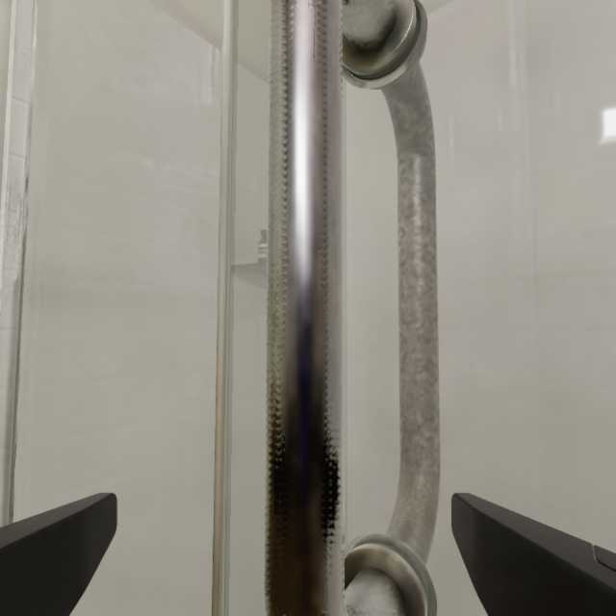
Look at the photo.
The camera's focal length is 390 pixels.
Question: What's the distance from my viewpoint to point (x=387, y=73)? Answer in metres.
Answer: 0.148 m

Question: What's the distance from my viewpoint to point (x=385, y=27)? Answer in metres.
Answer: 0.136 m

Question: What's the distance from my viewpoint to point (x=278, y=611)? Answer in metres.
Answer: 0.083 m

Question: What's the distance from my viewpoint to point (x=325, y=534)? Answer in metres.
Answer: 0.084 m

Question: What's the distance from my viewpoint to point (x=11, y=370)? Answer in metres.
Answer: 0.735 m

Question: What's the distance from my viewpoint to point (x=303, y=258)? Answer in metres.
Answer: 0.086 m

